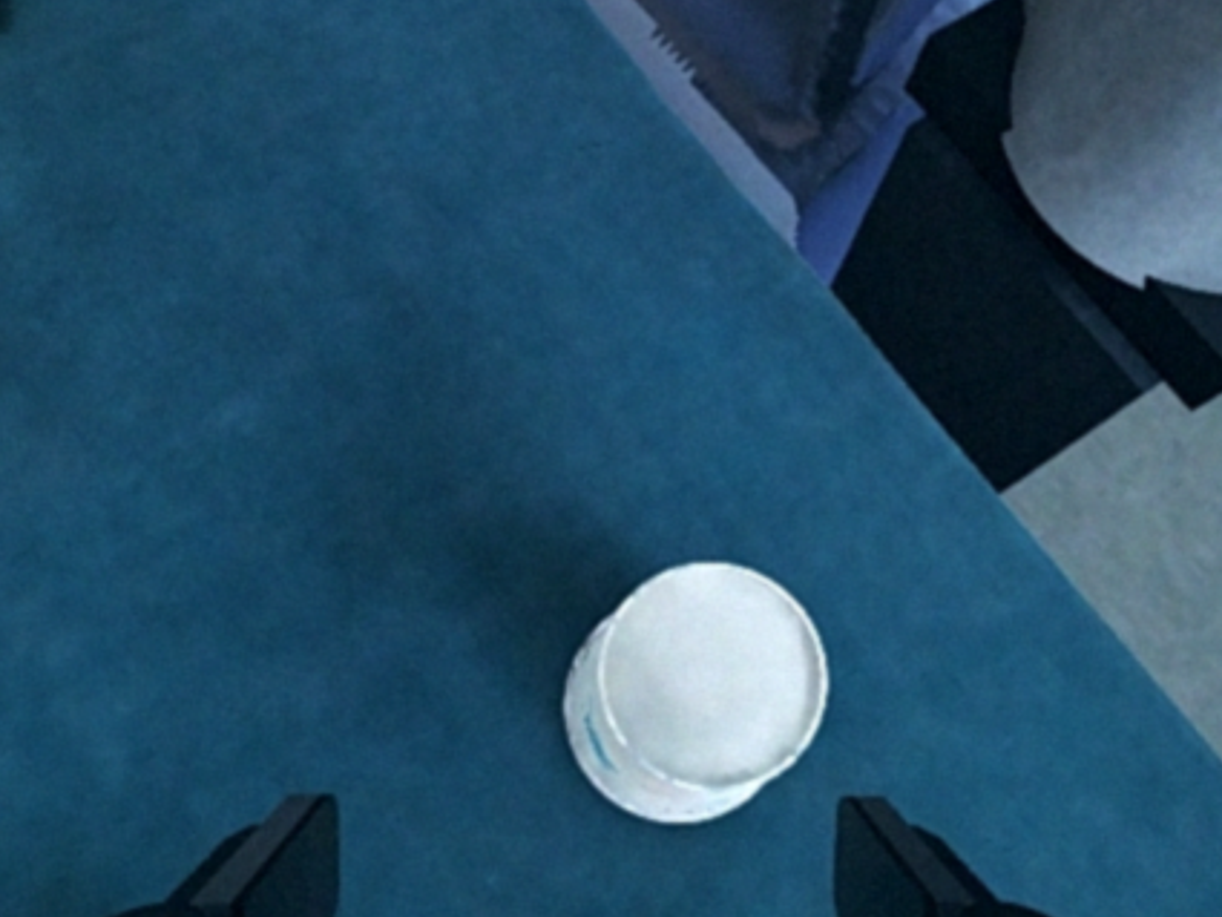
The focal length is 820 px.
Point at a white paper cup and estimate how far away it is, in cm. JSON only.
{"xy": [642, 720], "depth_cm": 18.8}
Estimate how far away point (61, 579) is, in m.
0.27
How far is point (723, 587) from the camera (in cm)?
19.7
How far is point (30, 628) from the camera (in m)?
0.26
